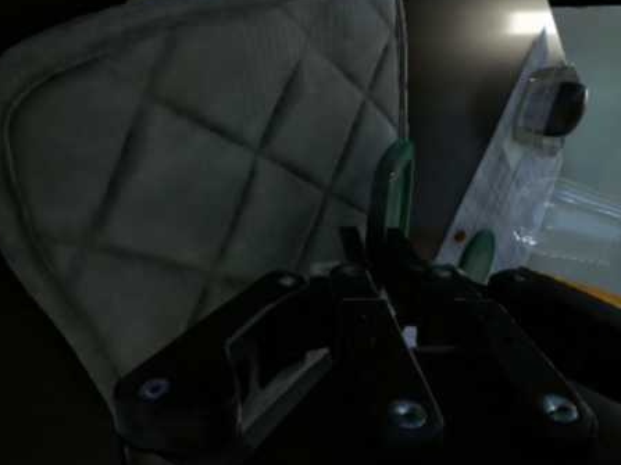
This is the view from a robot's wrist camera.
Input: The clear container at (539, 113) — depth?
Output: 40 centimeters
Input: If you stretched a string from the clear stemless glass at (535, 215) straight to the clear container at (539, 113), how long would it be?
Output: 11 centimeters
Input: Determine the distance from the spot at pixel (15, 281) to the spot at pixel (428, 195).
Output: 28 centimeters
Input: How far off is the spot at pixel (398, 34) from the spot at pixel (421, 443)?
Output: 21 centimeters
